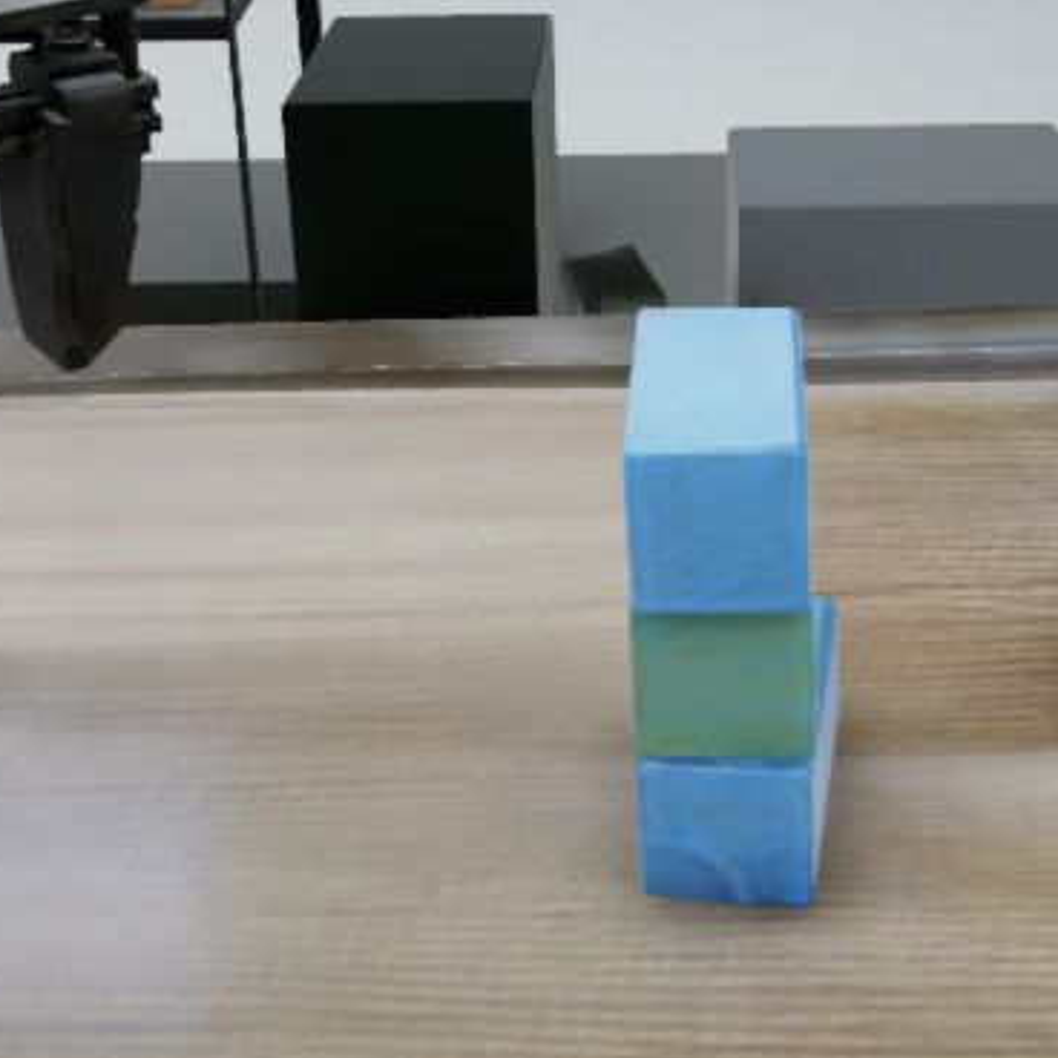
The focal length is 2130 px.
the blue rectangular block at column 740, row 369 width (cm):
2.9
